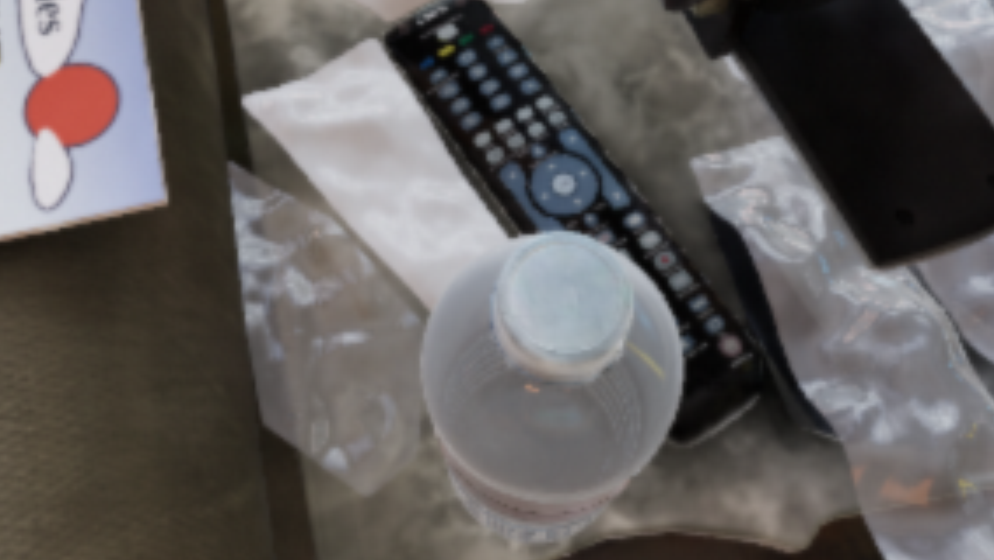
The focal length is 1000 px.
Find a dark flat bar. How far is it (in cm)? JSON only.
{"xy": [929, 152], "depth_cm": 26.2}
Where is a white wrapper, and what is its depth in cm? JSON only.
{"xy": [341, 131], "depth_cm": 39.6}
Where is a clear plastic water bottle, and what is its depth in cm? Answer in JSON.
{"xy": [523, 442], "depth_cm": 21.0}
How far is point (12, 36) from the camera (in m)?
0.280
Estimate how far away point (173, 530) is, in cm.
26.9
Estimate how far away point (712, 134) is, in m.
0.423
